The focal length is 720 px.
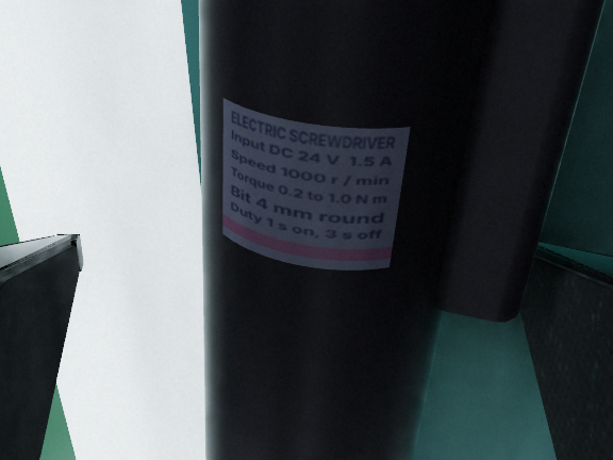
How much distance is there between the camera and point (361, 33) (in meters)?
0.066

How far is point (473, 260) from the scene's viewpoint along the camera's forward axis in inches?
3.36

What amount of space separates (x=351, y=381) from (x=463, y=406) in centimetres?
4.7

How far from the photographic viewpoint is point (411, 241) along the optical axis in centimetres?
8.0

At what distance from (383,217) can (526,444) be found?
7.2 centimetres

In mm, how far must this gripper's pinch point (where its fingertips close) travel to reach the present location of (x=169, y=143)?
29

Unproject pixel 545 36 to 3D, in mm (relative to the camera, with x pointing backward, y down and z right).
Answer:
(-71, -19, 23)

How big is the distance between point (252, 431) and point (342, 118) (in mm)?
47

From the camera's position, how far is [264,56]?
7.0 cm

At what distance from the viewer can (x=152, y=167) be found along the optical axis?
120mm

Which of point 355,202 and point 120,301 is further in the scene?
point 120,301

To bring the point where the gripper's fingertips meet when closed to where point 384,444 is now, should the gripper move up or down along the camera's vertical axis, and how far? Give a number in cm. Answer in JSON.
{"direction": "down", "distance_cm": 2.6}

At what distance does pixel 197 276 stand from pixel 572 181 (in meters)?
0.065

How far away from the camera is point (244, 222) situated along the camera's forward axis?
0.264 ft

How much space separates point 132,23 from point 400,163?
0.181 ft

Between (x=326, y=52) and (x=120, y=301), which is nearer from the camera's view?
(x=326, y=52)

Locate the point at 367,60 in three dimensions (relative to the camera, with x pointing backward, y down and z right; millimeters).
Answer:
(-67, -16, 6)

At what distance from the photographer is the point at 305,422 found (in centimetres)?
9.2

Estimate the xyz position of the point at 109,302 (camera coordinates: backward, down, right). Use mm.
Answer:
(-138, 14, -39)

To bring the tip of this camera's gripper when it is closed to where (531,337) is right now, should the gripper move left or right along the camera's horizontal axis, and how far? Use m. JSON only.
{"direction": "right", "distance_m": 0.033}

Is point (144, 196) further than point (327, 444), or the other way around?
point (144, 196)

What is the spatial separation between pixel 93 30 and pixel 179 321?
55mm

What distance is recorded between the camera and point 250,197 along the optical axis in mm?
78

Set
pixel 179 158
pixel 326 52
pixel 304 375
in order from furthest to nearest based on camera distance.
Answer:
pixel 179 158, pixel 304 375, pixel 326 52

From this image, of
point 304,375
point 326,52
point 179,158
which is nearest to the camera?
point 326,52

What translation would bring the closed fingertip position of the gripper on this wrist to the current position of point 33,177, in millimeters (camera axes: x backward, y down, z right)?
(-20, -13, -48)

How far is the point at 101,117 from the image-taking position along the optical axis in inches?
4.63
